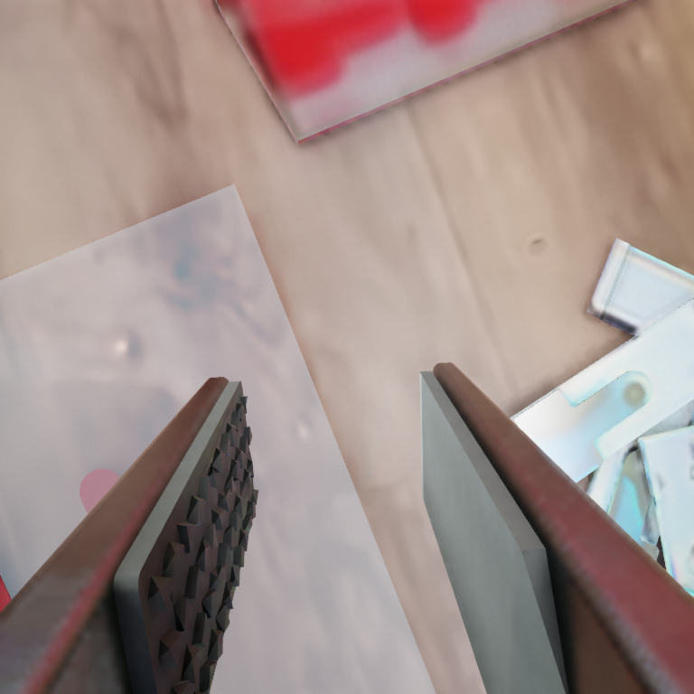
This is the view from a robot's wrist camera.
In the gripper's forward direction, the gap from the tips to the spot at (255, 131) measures 0.060 m.
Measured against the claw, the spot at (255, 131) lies left.
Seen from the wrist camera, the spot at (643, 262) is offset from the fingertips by 0.084 m to the right.
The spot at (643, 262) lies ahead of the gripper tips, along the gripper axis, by 0.052 m.
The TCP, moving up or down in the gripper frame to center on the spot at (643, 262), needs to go 0.026 m up.
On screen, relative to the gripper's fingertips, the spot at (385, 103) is higher.
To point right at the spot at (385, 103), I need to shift 0.014 m to the right and 0.067 m up.
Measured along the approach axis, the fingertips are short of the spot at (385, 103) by 0.061 m.
